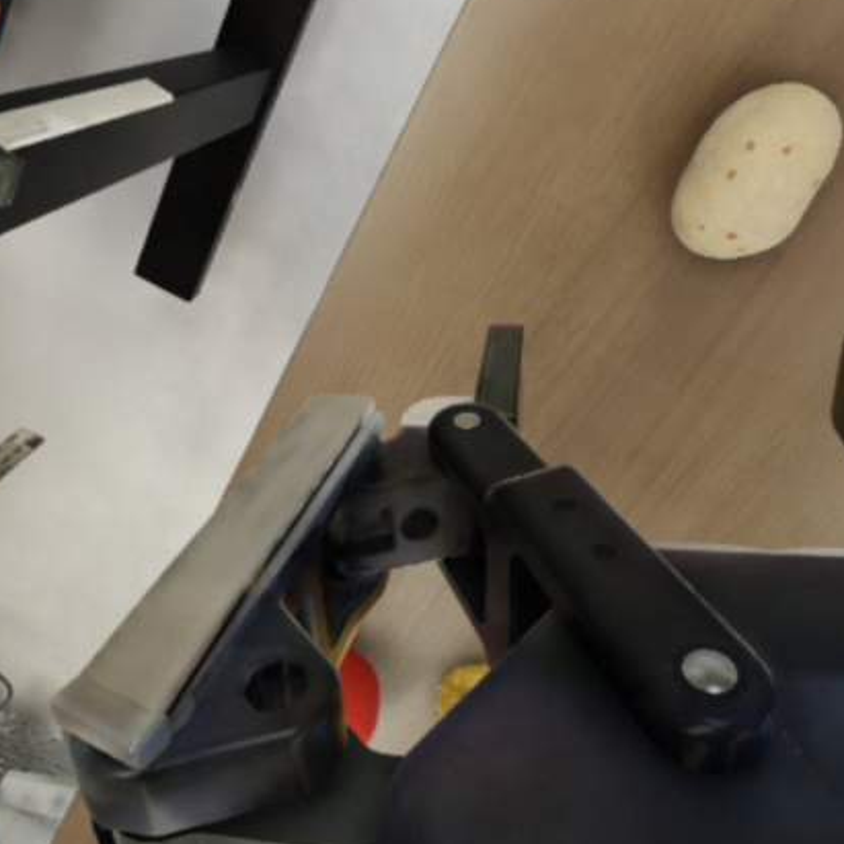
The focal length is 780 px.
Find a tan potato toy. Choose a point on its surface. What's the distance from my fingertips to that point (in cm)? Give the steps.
Where the fingertips would meet: pixel (674, 356), depth ≈ 16.9 cm
Tan potato toy: pixel (713, 202), depth ≈ 24.9 cm
Forward = object depth - fingertip depth = 24.9 - 16.9 = 8.0 cm
Right of the fingertips ≈ 3.0 cm
Down from the fingertips ≈ -4.6 cm
Straight-line distance = √(forward² + right² + down²) = √(8.0² + 3.0² + (-4.6)²) = 9.7 cm
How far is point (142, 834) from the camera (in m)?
0.069
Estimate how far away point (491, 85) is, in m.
0.270
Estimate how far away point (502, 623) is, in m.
0.102
